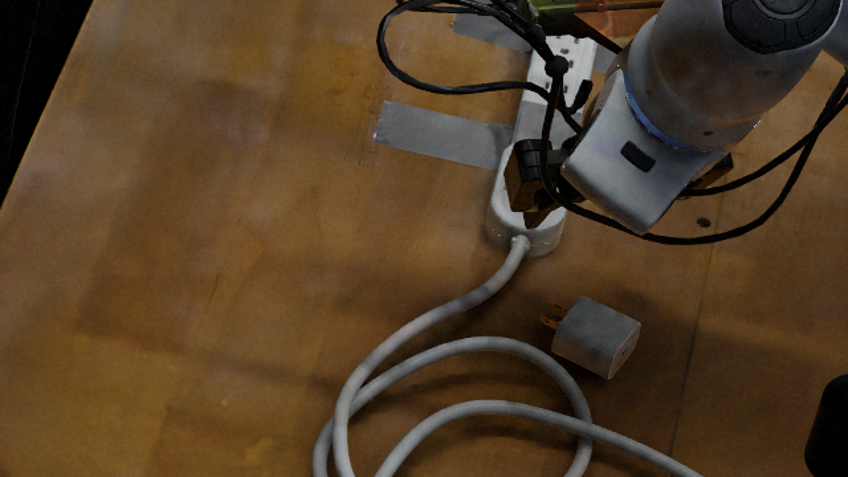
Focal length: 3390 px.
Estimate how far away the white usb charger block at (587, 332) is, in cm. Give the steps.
Actual size ≈ 4.2 cm
Edges: (573, 361), (601, 304)
Size in the image = √((601 − 573)² + (361 − 304)²) = 64 px
Distance = focal length × actual size / size in the image = 3390 × 4.2 / 64 = 222.5 cm
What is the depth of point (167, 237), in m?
2.184
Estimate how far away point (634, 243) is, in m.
2.248
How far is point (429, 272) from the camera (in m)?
2.197
